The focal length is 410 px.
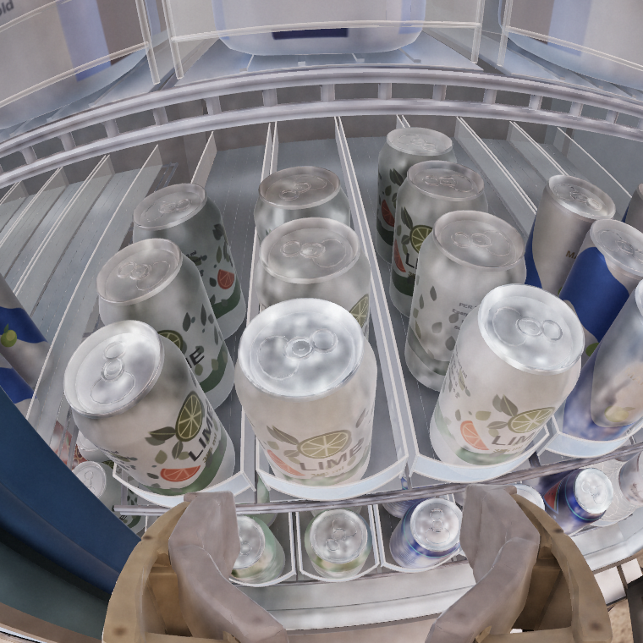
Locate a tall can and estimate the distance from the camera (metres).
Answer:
(640,362), 0.166 metres

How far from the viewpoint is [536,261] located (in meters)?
0.263

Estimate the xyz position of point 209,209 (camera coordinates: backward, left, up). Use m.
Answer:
(-0.264, 0.075, 0.076)

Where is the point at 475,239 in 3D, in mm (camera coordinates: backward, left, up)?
(-219, -86, 48)

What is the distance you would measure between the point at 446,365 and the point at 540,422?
8.5 centimetres

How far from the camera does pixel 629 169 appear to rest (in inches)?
17.33

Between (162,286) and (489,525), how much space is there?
185mm

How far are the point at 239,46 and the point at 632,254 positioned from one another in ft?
0.751

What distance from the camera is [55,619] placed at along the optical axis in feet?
0.580

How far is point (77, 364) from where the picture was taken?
0.588ft

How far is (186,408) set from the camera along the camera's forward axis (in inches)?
7.27

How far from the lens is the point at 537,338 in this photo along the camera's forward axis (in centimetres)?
17.1

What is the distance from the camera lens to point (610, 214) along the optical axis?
214 mm

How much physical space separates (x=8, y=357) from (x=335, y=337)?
0.971 feet

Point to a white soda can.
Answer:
(299, 379)

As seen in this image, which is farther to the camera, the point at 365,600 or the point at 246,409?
the point at 365,600

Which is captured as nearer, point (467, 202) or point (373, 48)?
point (373, 48)

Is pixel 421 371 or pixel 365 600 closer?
pixel 421 371

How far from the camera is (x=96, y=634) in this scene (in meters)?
0.213
